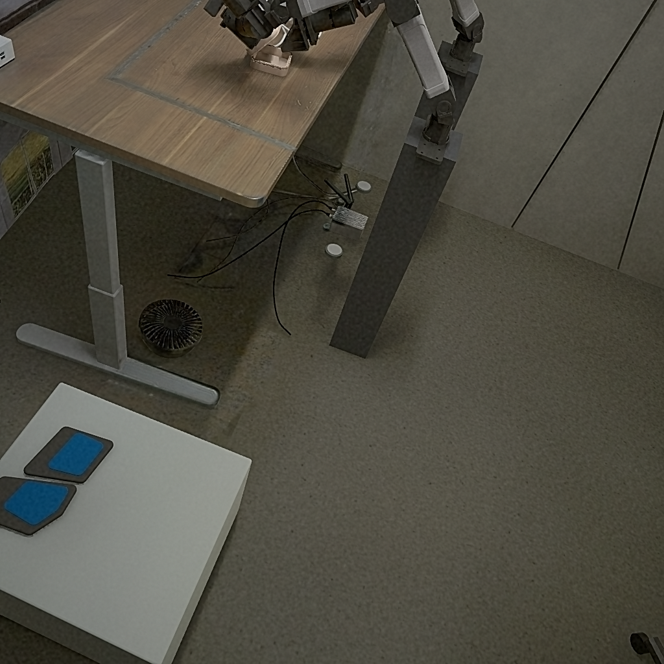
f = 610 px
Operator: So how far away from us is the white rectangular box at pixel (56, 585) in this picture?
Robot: approximately 1.25m
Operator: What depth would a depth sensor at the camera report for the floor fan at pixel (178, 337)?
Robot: approximately 1.97m
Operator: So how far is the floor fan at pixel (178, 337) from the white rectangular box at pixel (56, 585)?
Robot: approximately 0.89m
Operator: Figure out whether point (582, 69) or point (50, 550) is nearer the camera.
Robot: point (50, 550)
